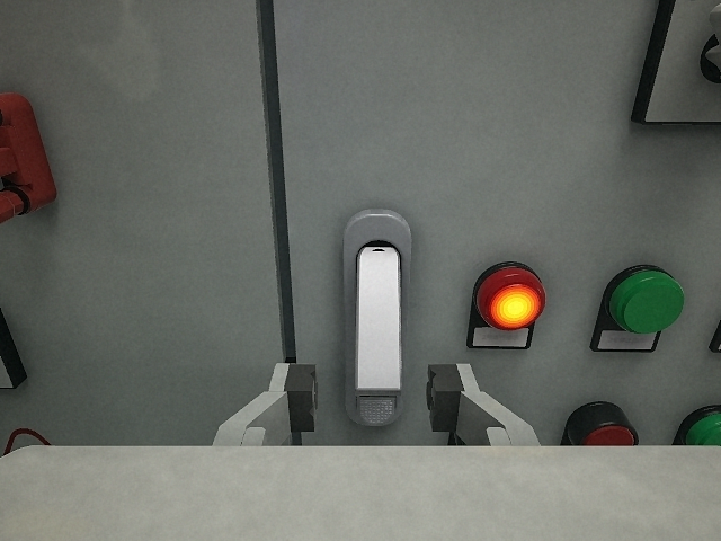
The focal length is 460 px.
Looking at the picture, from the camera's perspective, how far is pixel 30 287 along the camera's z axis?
22.1cm

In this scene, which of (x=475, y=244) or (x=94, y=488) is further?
(x=475, y=244)

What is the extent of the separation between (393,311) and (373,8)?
0.381ft

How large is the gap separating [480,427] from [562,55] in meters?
0.139

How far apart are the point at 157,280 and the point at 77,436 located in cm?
12.1

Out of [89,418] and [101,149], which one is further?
[89,418]

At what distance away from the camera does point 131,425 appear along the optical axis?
0.258m

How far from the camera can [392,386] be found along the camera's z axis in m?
0.181

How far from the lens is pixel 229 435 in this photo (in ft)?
0.425

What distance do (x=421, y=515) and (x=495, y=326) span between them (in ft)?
0.409

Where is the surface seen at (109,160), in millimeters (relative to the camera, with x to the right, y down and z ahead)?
(-106, -47, 193)

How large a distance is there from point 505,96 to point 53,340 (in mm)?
245

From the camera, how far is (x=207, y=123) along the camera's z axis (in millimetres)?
186

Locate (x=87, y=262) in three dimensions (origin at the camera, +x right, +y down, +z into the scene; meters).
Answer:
(-0.128, -0.004, 0.214)

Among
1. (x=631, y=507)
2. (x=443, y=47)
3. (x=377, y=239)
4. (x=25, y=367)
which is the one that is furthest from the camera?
(x=25, y=367)

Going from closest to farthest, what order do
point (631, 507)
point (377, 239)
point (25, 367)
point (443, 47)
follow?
point (631, 507)
point (443, 47)
point (377, 239)
point (25, 367)

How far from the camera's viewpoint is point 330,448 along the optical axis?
0.382 ft

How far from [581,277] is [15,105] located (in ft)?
0.814

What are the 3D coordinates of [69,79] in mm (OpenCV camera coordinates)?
(-115, -75, 180)

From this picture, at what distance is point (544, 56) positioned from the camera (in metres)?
0.173

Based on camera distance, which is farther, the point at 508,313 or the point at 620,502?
the point at 508,313

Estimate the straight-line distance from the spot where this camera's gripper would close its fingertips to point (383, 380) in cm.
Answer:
1.4

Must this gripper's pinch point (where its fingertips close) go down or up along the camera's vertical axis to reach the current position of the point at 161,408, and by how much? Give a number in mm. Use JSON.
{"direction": "down", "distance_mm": 37}

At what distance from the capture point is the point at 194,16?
169 mm

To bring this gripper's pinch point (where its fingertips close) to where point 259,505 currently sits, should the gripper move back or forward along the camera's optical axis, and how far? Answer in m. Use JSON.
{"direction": "back", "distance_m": 0.069}

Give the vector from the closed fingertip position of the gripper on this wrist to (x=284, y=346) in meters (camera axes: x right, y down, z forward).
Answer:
(-0.044, 0.001, 0.070)

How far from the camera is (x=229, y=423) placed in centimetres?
13.4
